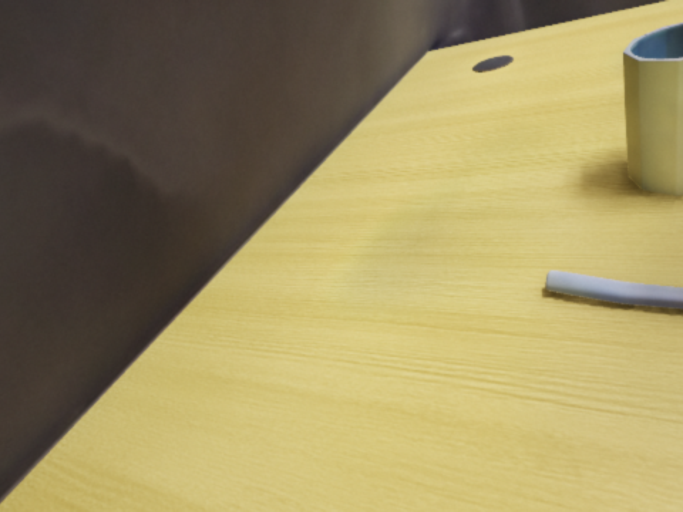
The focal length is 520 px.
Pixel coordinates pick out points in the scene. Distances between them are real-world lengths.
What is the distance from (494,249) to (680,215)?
12.9 centimetres

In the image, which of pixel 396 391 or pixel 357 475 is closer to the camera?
pixel 357 475

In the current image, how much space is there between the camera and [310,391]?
349mm

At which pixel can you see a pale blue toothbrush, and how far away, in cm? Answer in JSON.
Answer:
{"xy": [592, 285], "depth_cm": 33.2}

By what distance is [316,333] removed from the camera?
39.8 centimetres

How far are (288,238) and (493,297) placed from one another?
0.240 metres

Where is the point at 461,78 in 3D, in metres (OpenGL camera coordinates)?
(0.179, 0.264, -0.786)

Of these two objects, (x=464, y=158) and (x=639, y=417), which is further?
(x=464, y=158)

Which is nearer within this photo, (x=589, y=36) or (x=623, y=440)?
(x=623, y=440)

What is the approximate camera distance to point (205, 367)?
0.406 m

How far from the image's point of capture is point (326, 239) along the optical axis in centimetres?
51.3

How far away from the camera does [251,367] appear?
38.9 cm

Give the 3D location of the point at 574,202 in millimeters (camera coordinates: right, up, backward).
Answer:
(190, 44, -434)

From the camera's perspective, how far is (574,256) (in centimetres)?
37.9

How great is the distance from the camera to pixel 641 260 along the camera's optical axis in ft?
1.164

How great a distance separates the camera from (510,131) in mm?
584

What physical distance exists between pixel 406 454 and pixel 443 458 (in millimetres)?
21

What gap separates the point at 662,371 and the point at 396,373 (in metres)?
0.147
